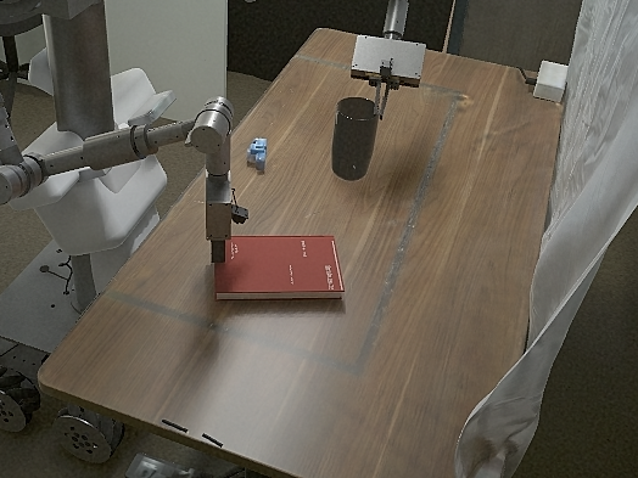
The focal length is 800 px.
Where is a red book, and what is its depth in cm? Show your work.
Location: (313, 266)
Edge pixels: (214, 268), (339, 267)
Span in the image = sqrt((339 - 214)**2 + (268 - 267)**2) = 125 px
True span ~ 23.5 cm
Distance = focal length * true span / span in the image = 800 * 23.5 / 125 = 150.4 cm
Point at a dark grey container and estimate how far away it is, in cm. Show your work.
Location: (353, 131)
Edge pixels: (349, 181), (359, 97)
Span in the image = sqrt((359 - 349)**2 + (181 - 97)**2) = 85 px
True span ~ 18.5 cm
Distance = focal length * true span / span in the image = 800 * 18.5 / 85 = 174.1 cm
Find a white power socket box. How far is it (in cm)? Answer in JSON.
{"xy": [550, 91], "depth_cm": 210.9}
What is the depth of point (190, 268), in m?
1.541
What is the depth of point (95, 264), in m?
2.106
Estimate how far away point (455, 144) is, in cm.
193.7
